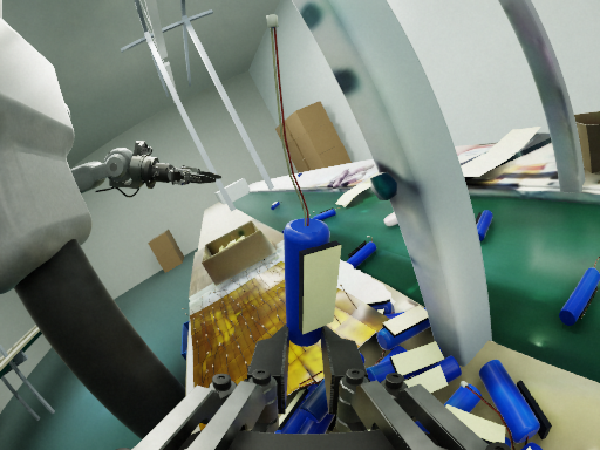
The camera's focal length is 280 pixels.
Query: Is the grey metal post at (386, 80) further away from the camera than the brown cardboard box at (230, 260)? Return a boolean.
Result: False
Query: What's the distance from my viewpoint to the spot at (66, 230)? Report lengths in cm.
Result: Somewhere near 27.9 centimeters.
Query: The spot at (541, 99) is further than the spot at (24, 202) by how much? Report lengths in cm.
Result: The spot at (541, 99) is 5.7 centimeters farther back.
